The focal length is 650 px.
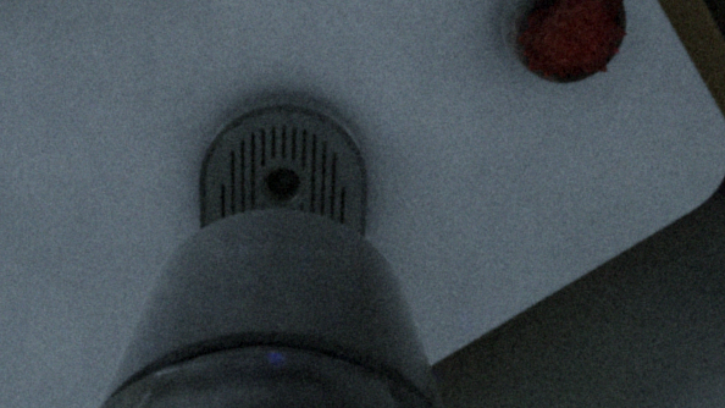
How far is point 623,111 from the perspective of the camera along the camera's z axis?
45.2 cm

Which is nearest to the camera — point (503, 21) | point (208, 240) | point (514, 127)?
point (208, 240)

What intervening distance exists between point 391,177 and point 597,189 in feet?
0.463

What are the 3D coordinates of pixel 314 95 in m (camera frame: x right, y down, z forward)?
(-0.033, -0.072, 0.425)

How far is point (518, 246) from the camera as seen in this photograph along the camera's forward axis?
48.1cm

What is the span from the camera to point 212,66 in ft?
1.344

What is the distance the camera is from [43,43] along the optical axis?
0.392m

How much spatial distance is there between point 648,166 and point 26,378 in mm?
475

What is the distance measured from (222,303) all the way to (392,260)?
0.301 meters

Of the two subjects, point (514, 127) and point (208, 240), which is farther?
point (514, 127)

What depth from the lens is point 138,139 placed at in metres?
0.423

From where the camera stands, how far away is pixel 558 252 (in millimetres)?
486

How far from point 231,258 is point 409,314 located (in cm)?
6.4

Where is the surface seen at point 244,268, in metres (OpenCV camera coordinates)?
(-0.037, 0.019, 0.199)

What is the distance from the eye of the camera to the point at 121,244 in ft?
1.476

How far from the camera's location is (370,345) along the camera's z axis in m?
0.177

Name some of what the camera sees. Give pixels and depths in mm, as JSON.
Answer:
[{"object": "red succulent", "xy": [540, 37], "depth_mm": 365}]
